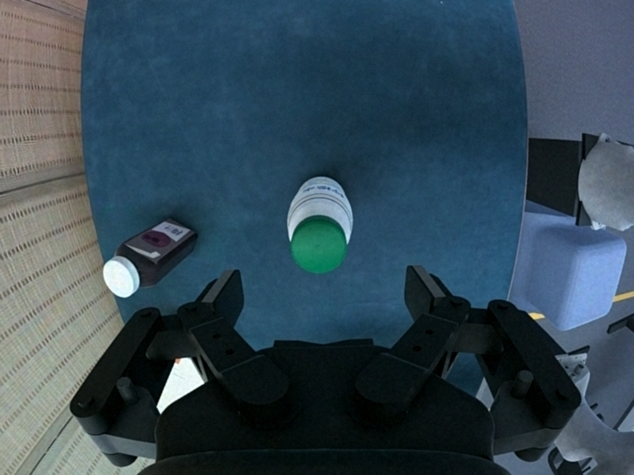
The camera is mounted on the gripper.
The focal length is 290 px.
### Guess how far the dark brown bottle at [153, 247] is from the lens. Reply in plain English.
From the viewpoint of this photo, the dark brown bottle at [153, 247] is 0.315 m away.

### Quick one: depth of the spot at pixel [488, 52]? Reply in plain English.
The range from the camera to the spot at pixel [488, 52] is 0.314 m.

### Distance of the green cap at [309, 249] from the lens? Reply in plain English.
Looking through the camera, the green cap at [309, 249] is about 0.209 m away.

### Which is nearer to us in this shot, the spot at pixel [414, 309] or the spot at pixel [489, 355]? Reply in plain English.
Measured from the camera, the closer of the spot at pixel [414, 309] and the spot at pixel [489, 355] is the spot at pixel [489, 355].

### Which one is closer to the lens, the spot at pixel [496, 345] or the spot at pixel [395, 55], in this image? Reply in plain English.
For the spot at pixel [496, 345] versus the spot at pixel [395, 55], closer to the camera is the spot at pixel [496, 345].

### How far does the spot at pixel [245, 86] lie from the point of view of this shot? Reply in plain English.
In camera coordinates, the spot at pixel [245, 86] has a depth of 0.346 m.

